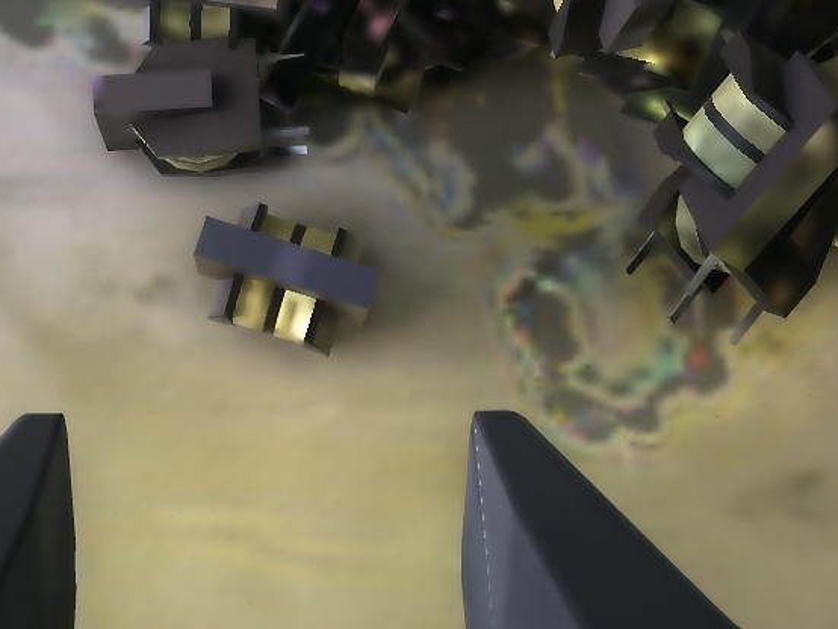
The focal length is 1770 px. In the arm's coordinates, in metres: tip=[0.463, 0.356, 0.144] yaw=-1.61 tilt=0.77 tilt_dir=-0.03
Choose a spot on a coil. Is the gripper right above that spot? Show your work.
Coil: at (256, 263)
Spot straight below the gripper: (266, 505)
Gap right in the image ≈ -0.001 m
Gap up in the image ≈ 0.019 m
Image right, in the arm's axes = (cos(yaw), sin(yaw)) = (cos(-1.61), sin(-1.61)) = (-0.039, -0.999)
Image up, in the arm's axes = (-sin(yaw), cos(yaw)) = (0.999, -0.039)
Move = gap right × image right + gap up × image up = -0.001 × (-0.039, -0.999) + 0.019 × (0.999, -0.039) = (0.019, 0.000) m
Goal = tip + move = (0.463, 0.356) + (0.019, 0.000) = (0.482, 0.356) m
Length of the move = √(0.019² + 0.000²) = 0.019 m
Lined up (within 0.02 m)? 0.019 < 0.02, so yes
